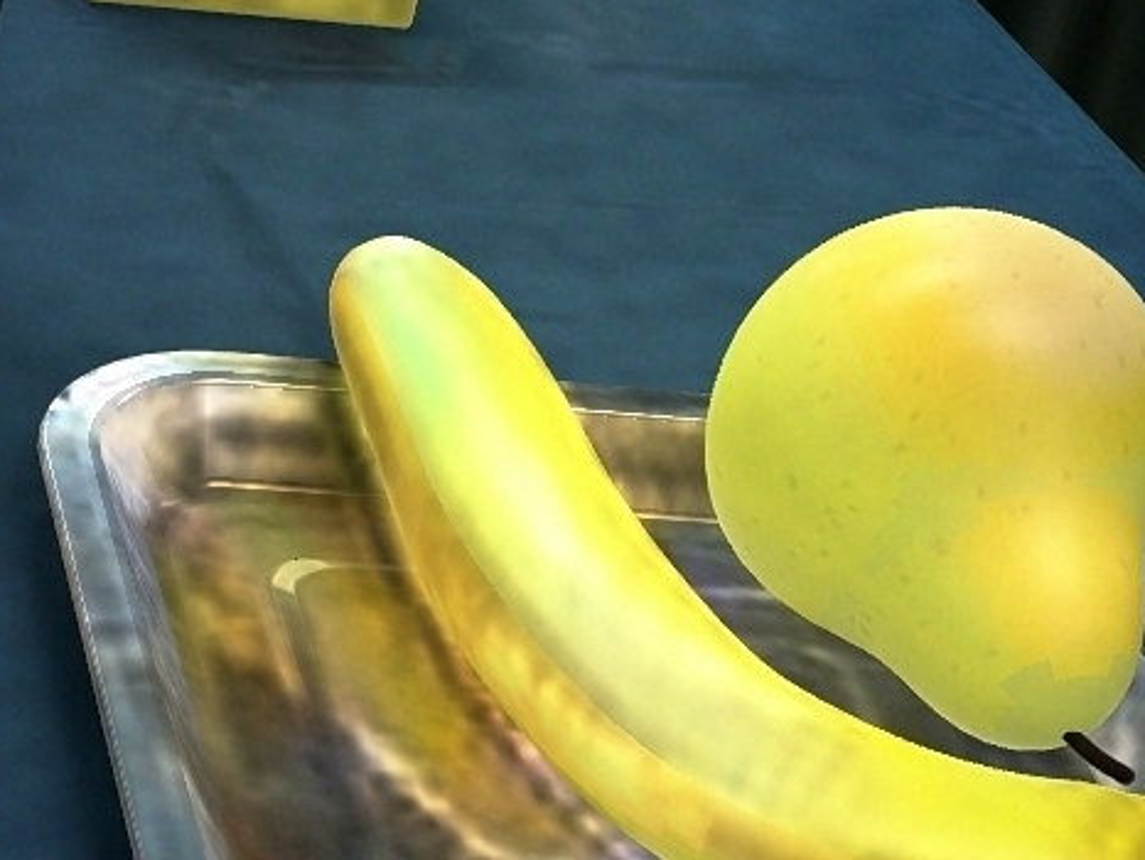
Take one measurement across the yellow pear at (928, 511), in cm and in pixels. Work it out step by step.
Physical size: about 7.6 cm
Endpoints: (911, 688), (959, 209)
Apparent size = sqrt((959 - 911)^2 + (688 - 209)^2) = 481 px
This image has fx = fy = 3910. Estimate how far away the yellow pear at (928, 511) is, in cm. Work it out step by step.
Depth = focal length * physical size / apparent size = 3910 * 7.6 / 481 = 61.8 cm
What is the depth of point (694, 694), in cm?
57.6
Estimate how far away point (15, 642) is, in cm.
60.0
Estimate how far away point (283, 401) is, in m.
0.65
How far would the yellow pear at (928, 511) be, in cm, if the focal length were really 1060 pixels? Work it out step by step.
Depth = focal length * physical size / apparent size = 1060 * 7.6 / 481 = 16.7 cm
